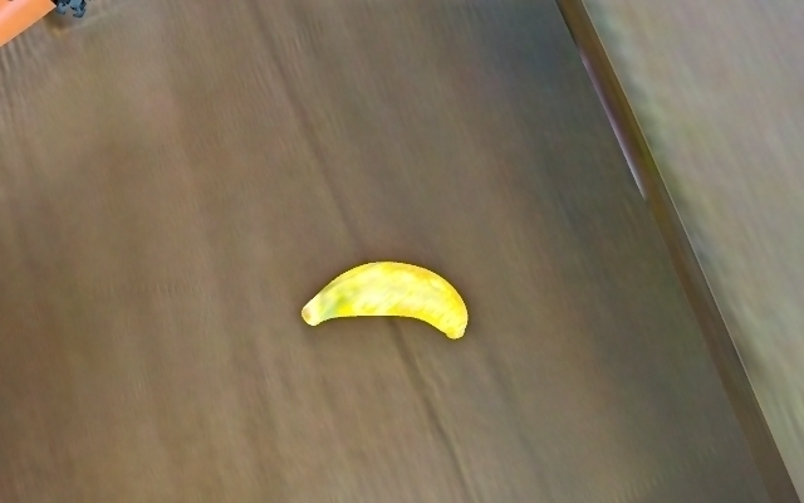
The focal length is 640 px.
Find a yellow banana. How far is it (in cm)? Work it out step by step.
Location: (417, 289)
Endpoints: (320, 290), (464, 303)
Size in pixels = √((464 − 320)² + (303 − 290)²) = 145 px
Actual size ≈ 6.5 cm
Depth = focal length × actual size / size in pixels = 640 × 6.5 / 145 = 28.7 cm
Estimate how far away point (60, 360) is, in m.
0.292
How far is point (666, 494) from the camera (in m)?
0.283
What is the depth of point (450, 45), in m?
0.319
